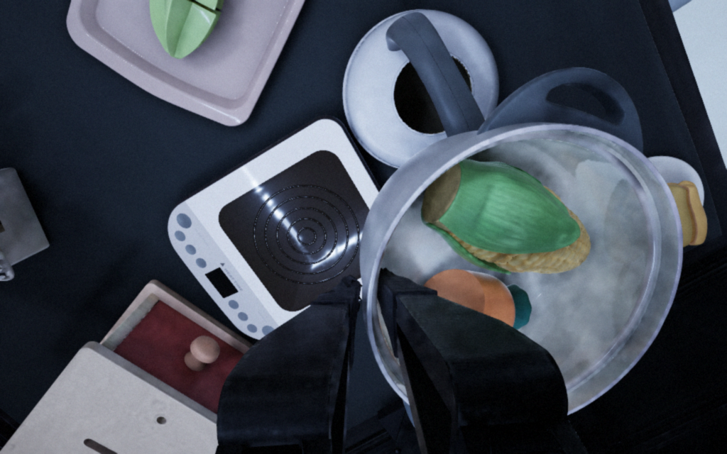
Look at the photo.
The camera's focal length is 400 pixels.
- Give me the direct distance from the toy corn @ (500, 237) to the surface at (617, 252).
- 6.3 centimeters
- Tell me the distance between the camera and the toy corn @ (500, 237).
- 14.1 centimeters
- Camera-to-surface at (326, 330) range?
- 9.6 centimeters
- Which object has the greater depth, the surface at (449, 380) or the surface at (256, 52)?
- the surface at (256, 52)
- Estimate how far the surface at (449, 380) lies from the surface at (521, 142) in the physical scene.
- 13.2 centimeters
